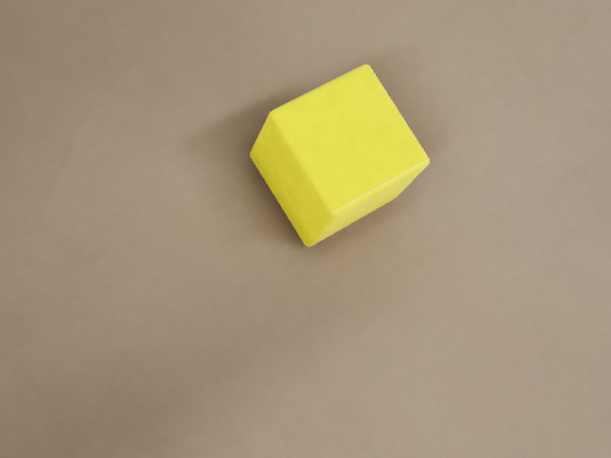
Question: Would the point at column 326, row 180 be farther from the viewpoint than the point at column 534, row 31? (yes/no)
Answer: no

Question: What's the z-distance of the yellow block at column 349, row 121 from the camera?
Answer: 15.9 inches

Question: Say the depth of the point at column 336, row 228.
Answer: 16.8 inches

